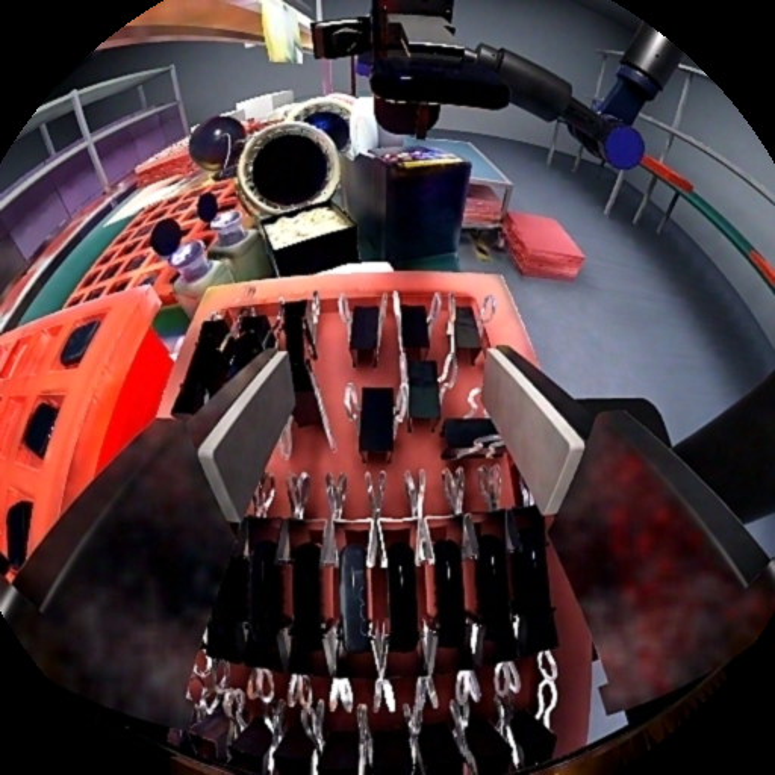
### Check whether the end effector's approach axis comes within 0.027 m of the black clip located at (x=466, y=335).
no

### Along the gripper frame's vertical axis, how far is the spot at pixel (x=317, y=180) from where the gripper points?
0.140 m up

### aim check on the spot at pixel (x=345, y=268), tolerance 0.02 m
no

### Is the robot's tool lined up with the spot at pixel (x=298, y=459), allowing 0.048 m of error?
no

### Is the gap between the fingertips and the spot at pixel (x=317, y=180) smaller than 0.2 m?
no

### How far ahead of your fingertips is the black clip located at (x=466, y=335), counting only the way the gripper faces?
0.078 m

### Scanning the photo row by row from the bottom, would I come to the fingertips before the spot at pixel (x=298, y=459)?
no

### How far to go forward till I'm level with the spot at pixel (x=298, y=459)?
0.034 m

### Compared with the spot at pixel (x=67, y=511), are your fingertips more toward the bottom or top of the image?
top

